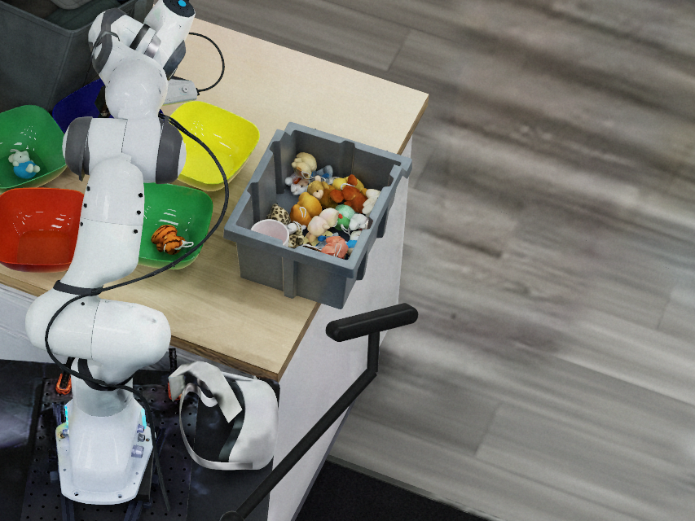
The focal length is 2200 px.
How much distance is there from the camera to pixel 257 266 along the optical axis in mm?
4370

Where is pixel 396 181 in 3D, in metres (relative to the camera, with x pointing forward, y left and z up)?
(4.382, -0.097, 0.158)

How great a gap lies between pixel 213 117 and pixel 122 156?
29.96 inches

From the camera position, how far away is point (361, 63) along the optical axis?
601.2 cm

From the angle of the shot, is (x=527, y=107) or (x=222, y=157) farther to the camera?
(x=527, y=107)

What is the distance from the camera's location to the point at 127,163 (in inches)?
151.33

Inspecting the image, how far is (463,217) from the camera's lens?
223.84 inches

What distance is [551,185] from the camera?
576.4 cm

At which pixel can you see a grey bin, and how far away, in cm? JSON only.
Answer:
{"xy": [270, 261], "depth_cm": 433.9}

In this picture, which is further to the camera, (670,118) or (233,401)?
(670,118)

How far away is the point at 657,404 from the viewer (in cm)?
534.0

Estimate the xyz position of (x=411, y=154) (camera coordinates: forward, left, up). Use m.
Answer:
(5.815, -0.170, 0.281)

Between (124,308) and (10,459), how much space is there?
1.629ft

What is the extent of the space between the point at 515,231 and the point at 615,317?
1.178 feet

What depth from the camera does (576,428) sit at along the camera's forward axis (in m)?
5.289

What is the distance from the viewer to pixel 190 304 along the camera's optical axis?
4.381 m

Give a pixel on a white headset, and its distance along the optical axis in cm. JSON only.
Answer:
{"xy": [255, 446], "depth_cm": 410.8}

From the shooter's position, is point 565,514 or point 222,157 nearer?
point 222,157

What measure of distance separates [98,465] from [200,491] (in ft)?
0.734
